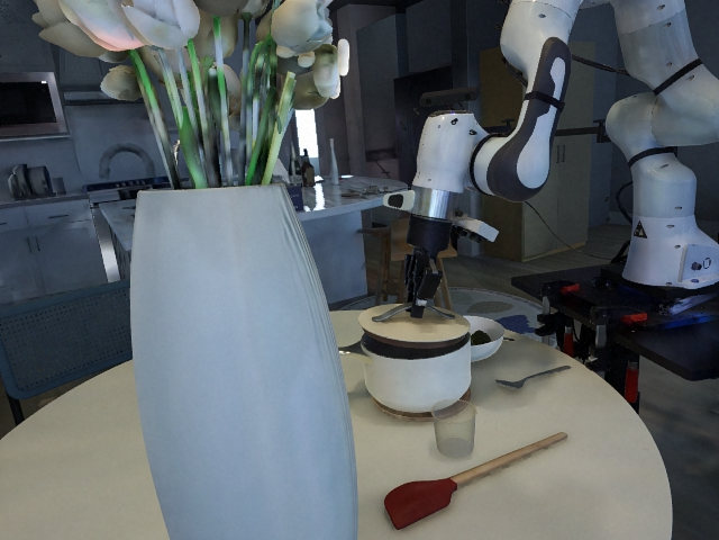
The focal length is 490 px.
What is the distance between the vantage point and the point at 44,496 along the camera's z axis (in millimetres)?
740

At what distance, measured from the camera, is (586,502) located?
0.638 metres

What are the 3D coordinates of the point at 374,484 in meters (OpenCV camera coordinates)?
(0.022, 0.306, 0.705)

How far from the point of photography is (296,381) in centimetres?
38.8

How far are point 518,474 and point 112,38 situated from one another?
2.289ft

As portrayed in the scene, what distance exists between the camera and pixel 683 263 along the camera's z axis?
3.247ft

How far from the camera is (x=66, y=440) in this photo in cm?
88.6

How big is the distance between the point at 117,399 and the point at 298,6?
3.076 feet

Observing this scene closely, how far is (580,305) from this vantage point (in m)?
1.094

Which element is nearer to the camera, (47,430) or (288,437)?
(288,437)

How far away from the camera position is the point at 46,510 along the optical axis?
710 mm

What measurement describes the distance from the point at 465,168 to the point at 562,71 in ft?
0.674

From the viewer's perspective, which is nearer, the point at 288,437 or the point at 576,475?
the point at 288,437

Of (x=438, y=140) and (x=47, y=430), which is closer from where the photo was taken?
(x=438, y=140)

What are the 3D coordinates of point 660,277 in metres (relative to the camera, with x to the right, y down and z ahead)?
(0.617, 0.015, 1.014)

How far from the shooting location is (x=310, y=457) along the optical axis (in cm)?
40.4

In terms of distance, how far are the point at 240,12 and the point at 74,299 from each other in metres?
1.435

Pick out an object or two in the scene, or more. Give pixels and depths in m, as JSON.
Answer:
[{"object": "cream flowers", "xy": [305, 34], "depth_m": 0.344}, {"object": "tall vase", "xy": [200, 359], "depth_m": 0.374}, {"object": "spatula", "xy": [406, 501], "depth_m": 0.644}, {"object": "cream disc", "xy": [393, 321], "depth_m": 0.884}, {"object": "clear cup", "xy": [457, 433], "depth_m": 0.730}, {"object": "chair", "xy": [75, 296], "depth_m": 1.545}]
